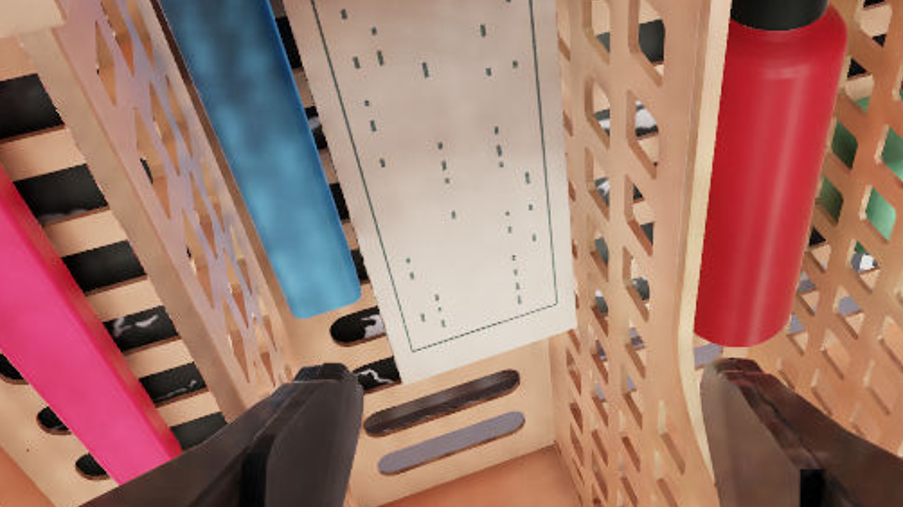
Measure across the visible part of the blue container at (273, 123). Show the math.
Real size ≈ 1.8 cm
Edge pixels: (217, 142), (305, 113)
Apparent size = √((305 − 217)² + (142 − 113)²) = 93 px
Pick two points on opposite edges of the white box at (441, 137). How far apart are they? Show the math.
Real size ≈ 4.4 cm
Edge pixels: (331, 160), (562, 112)
Apparent size = √((562 − 331)² + (160 − 112)²) = 236 px
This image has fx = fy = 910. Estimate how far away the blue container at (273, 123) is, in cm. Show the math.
Distance from the camera = focal length × real size ÷ apparent size = 910 × 1.8 ÷ 93 = 17.6 cm
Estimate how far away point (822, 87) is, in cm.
21.4
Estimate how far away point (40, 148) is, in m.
0.194
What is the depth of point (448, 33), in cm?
15.2
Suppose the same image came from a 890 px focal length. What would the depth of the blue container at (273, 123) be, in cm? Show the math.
Distance from the camera = focal length × real size ÷ apparent size = 890 × 1.8 ÷ 93 = 17.2 cm
